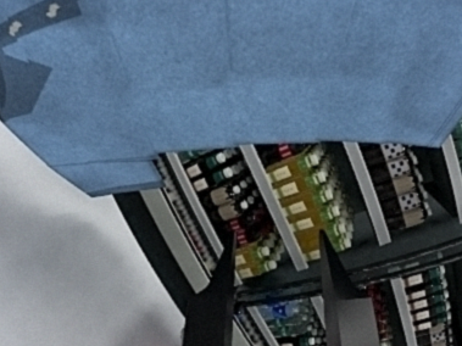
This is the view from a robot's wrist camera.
1. Lateral shift needed to align the end effector with pixel column 101, row 325? No need to be exact.
22 centimeters left.
2. right shift needed to reach pixel column 1, row 7? Yes or no?
No.
3. Approach-axis distance from fingertips to pixel column 1, row 7, please. No need to be exact.
9 centimeters.
